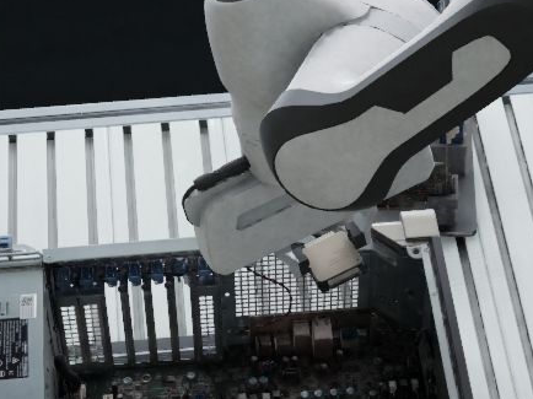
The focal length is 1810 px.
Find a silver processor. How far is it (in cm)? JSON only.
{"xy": [324, 258], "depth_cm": 149.9}
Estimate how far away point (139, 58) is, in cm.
319.3
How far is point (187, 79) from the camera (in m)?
3.15
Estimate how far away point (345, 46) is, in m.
1.26
